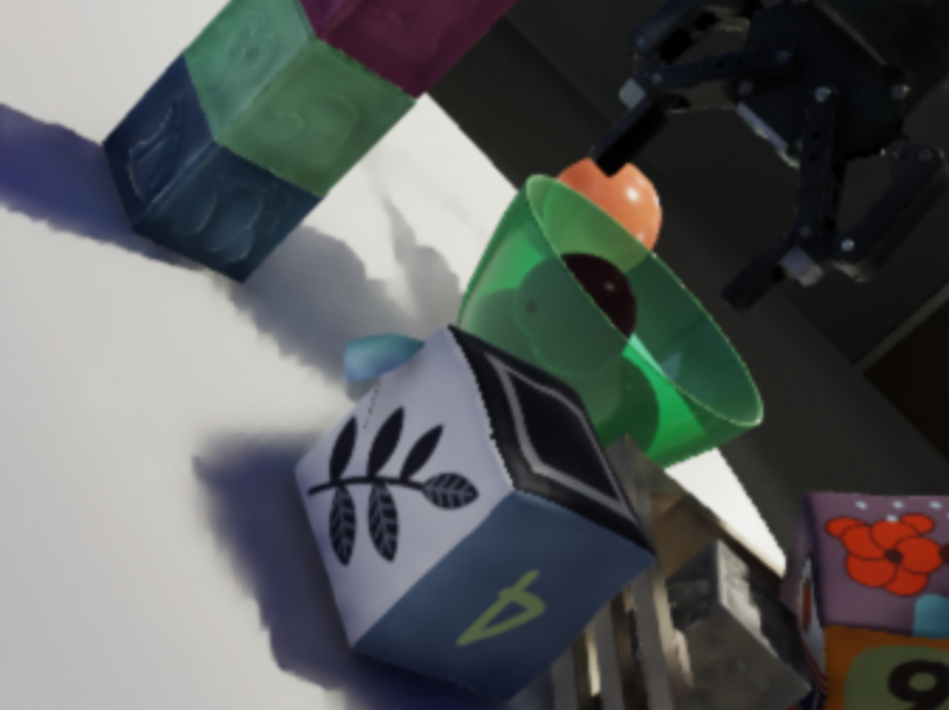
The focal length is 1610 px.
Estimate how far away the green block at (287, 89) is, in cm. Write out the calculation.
Real size ≈ 7.4 cm
Edges: (215, 17), (358, 160)
Apparent size = √((358 − 215)² + (160 − 17)²) = 202 px
Depth = focal length × real size / apparent size = 1610 × 7.4 / 202 = 59.0 cm
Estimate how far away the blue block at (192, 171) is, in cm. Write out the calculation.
Real size ≈ 7.5 cm
Edges: (131, 110), (272, 251)
Apparent size = √((272 − 131)² + (251 − 110)²) = 199 px
Depth = focal length × real size / apparent size = 1610 × 7.5 / 199 = 60.7 cm
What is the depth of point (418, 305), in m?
0.758
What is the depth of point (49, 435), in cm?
46.6
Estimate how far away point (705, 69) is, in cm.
69.0
